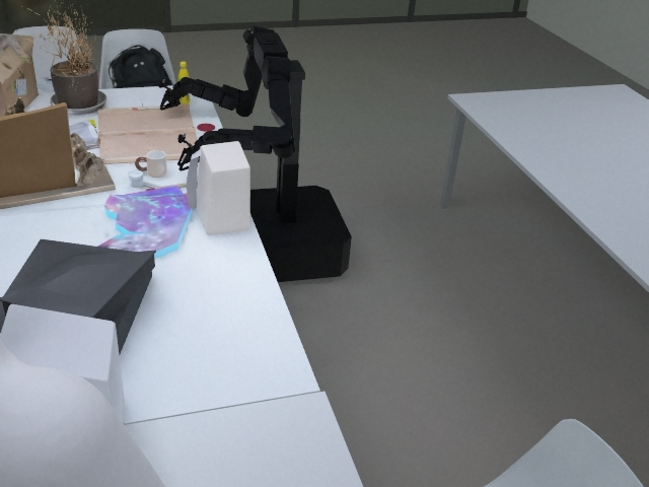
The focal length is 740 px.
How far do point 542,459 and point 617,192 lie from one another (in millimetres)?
1670

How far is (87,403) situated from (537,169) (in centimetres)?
260.3

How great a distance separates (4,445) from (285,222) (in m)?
2.537

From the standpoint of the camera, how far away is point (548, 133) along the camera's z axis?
12.876ft

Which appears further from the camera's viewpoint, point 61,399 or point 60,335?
point 60,335

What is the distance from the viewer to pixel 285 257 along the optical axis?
3758mm

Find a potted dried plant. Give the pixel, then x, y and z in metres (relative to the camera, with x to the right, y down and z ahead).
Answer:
(74, 88), at (-1.230, -0.761, 3.649)

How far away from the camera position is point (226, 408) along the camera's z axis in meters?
2.179

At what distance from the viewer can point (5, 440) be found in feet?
4.841

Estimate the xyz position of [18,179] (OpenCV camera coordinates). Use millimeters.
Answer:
(-1234, -260, 2992)

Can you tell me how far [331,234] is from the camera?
3861 mm

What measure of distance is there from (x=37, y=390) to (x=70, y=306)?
69.2cm

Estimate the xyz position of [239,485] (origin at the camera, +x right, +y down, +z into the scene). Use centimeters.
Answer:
(-22.4, 63.9, 195.8)

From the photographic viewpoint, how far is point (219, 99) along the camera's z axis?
375.1 centimetres

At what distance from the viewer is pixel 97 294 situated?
2.276 metres

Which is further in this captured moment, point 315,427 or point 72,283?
point 72,283

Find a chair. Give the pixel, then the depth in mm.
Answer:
(131, 38), 4578 mm

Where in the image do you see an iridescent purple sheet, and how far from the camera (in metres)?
(159, 221), 2.918 metres

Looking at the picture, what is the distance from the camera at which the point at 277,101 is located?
3.188m

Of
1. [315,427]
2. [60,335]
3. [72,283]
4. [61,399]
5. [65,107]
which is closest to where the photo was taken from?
[61,399]

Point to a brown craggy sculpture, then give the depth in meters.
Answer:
(27,151), 2.947 meters
